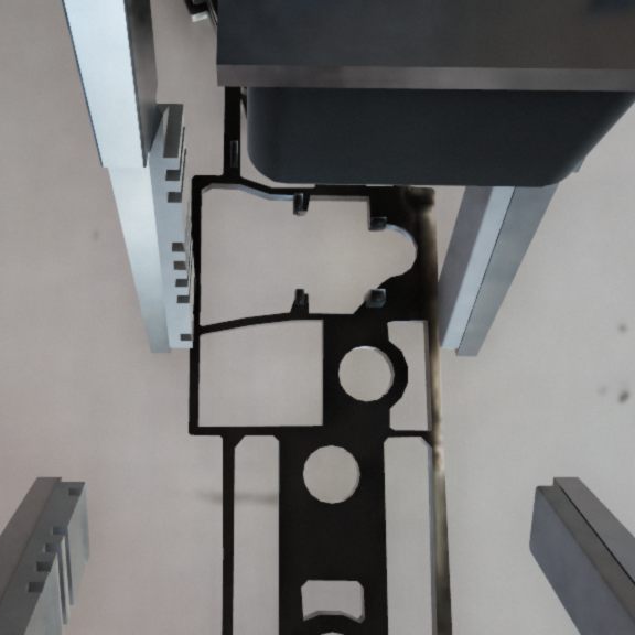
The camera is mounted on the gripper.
would 40 mm of forward travel leave the gripper short of pixel (180,314)
A. No
B. Yes
A.
What's the planar correction from the current tool axis to pixel (180,314)?
A. left 20 mm, down 25 mm
B. left 20 mm, up 25 mm
B.
Which horizontal and vertical shift centers the end effector on pixel (463,232)?
A. left 25 mm, up 39 mm
B. right 25 mm, up 39 mm
C. right 25 mm, down 39 mm
D. left 25 mm, down 39 mm
B.
